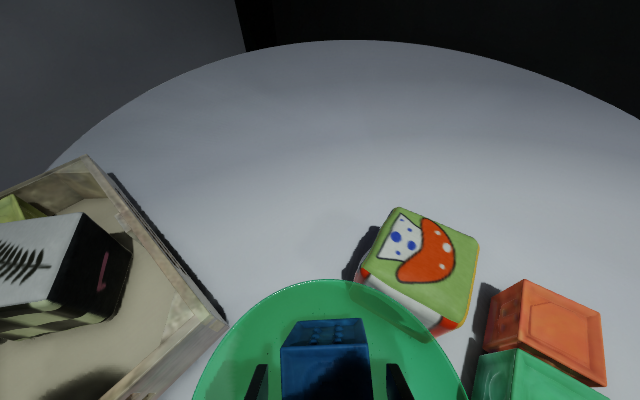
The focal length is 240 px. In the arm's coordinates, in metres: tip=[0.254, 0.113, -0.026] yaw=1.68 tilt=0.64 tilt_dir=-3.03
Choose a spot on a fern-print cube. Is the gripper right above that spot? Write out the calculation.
Fern-print cube: pixel (57, 261)
Where the gripper would land: (326, 374)
Gap right in the picture ≈ -0.205 m
Gap up in the picture ≈ 0.067 m
Picture right, in the arm's axes = (cos(yaw), sin(yaw)) = (cos(1.68), sin(1.68)) = (-0.109, 0.994)
Picture up, in the arm's axes = (-sin(yaw), cos(yaw)) = (-0.994, -0.109)
Move = gap right · picture right + gap up · picture up = -0.205 · (-0.109, 0.994) + 0.067 · (-0.994, -0.109) = (-0.044, -0.211) m
Goal = tip + move = (0.254, 0.113) + (-0.044, -0.211) = (0.210, -0.098) m
Length of the move = √((-0.044)² + (-0.211)²) = 0.216 m
Lined up (within 0.02 m)? 0.216 ≥ 0.02, so no
